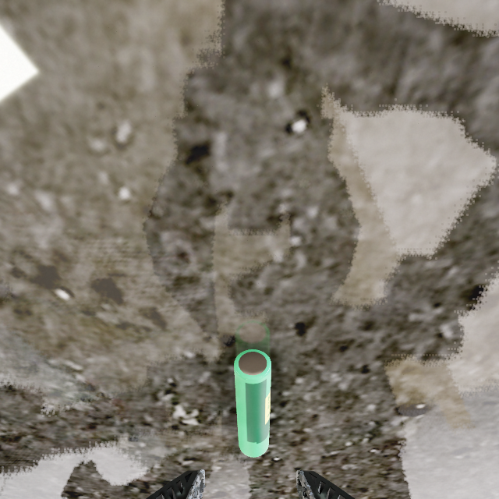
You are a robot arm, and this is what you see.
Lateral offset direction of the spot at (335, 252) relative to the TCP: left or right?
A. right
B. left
A.
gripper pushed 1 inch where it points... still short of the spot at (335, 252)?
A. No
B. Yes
A.
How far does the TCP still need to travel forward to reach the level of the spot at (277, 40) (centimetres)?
0.7 centimetres.
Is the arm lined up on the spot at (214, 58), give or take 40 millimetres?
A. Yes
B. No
B.
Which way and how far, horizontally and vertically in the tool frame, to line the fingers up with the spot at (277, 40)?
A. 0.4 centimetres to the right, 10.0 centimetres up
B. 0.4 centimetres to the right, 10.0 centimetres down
A.
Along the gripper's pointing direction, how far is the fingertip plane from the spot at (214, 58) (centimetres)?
0.8 centimetres.
